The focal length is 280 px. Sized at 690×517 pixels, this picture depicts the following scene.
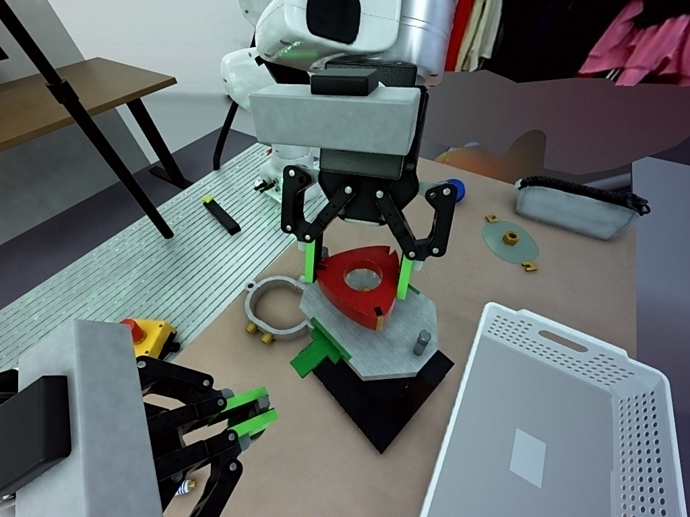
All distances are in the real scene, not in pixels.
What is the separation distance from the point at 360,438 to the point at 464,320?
0.25 meters

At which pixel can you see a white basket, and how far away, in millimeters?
(526, 400), 391 millimeters

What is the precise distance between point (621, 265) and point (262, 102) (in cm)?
71.4

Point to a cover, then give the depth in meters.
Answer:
(515, 239), 0.564 meters

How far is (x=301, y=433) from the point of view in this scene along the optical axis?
1.234 ft

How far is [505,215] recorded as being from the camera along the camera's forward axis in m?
0.64

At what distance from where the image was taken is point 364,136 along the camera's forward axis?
0.12m

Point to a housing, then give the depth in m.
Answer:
[251,297], 0.488 m

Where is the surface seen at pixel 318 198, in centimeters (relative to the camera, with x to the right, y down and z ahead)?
(-8.5, -19.1, 88.9)

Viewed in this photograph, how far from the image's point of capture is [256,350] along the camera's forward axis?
45.1cm

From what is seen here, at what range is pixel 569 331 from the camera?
1.217 feet

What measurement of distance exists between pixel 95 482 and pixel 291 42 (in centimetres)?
20.3

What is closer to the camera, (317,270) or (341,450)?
(317,270)

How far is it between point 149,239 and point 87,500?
34.28 inches

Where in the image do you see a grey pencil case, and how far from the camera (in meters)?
(551, 199), 0.588 meters

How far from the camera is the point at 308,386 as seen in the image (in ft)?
1.36

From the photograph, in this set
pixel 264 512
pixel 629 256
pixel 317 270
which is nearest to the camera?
pixel 317 270

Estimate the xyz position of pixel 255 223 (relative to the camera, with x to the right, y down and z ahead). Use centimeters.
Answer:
(-26.8, -10.5, 82.6)

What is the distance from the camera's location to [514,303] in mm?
493

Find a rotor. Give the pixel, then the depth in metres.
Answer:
(381, 300), 0.241 metres

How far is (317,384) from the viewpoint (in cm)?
41.6

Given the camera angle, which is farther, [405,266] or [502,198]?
[502,198]
